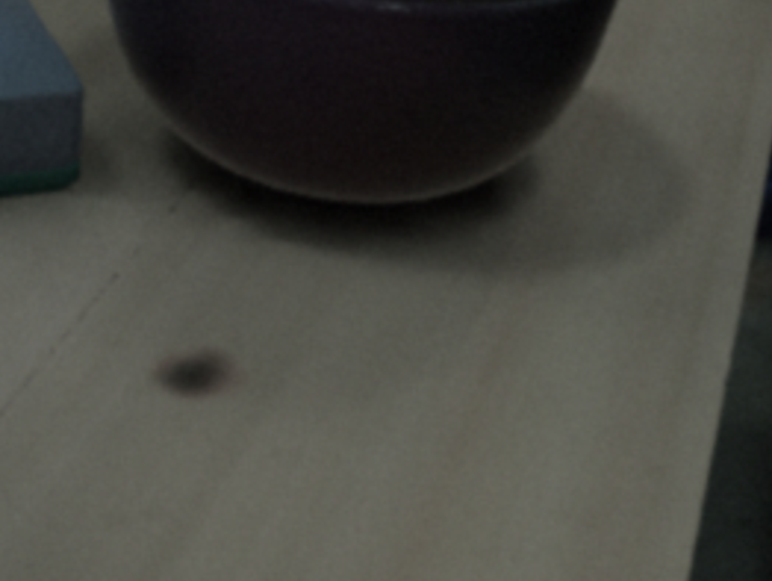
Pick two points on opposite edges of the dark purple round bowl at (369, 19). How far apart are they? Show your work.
True size ≈ 12.6 cm
Edge pixels: (109, 14), (612, 14)
Apparent size = 612 - 109 = 503 px
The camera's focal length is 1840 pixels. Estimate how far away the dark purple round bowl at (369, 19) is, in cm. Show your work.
Depth = focal length × true size / apparent size = 1840 × 12.6 / 503 = 46.1 cm
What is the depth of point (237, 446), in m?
0.395
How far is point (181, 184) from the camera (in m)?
0.492
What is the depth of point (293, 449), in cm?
39.7
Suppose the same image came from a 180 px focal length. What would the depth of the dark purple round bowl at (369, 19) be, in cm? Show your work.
Depth = focal length × true size / apparent size = 180 × 12.6 / 503 = 4.5 cm
